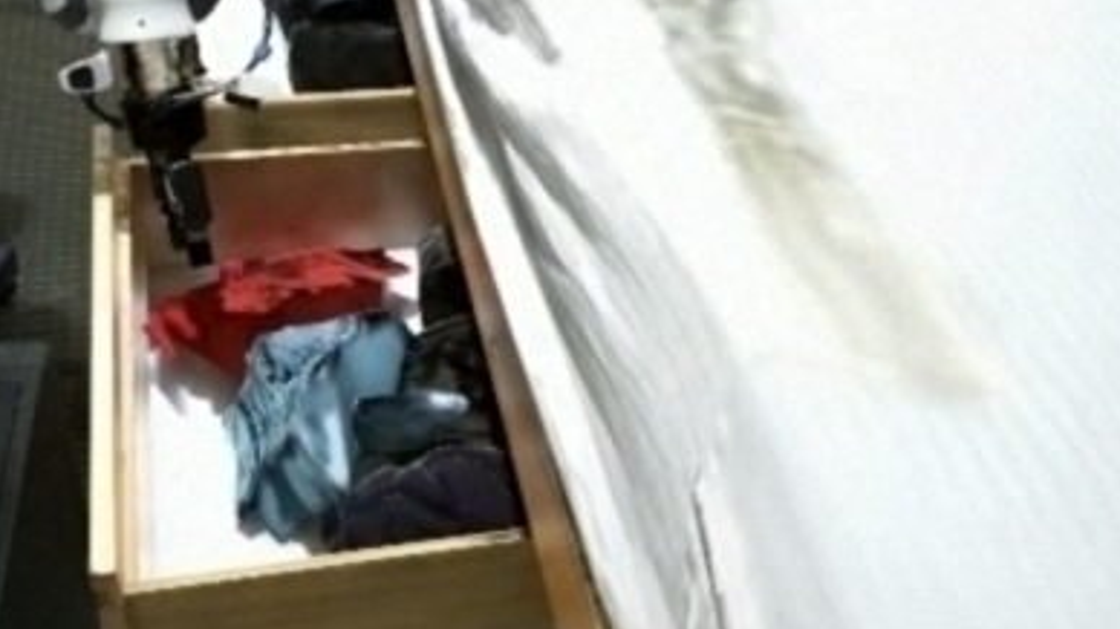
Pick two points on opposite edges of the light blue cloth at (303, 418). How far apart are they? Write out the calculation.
Physical size ≈ 21.3 cm
Endpoints: (236, 468), (413, 337)
Size in the image = √((413 - 236)² + (468 - 337)²) = 220 px
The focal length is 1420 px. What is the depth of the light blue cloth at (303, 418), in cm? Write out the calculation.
Distance = focal length · physical size / size in the image = 1420 · 21.3 / 220 = 137.5 cm
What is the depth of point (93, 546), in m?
1.093
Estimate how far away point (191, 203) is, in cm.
132.4
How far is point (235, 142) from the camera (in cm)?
166.3
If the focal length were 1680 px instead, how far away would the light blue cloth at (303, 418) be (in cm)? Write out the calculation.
Distance = focal length · physical size / size in the image = 1680 · 21.3 / 220 = 162.7 cm
